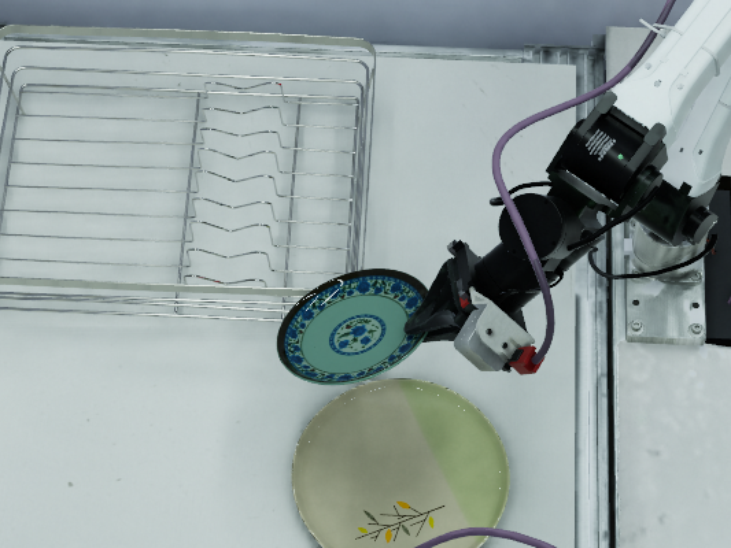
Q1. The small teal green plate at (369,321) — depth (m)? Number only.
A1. 2.03

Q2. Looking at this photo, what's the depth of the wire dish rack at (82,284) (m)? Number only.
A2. 2.10

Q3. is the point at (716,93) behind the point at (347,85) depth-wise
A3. No

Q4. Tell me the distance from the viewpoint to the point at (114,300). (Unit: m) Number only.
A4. 2.15

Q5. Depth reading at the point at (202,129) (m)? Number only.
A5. 2.22

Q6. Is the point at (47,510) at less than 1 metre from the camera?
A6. No

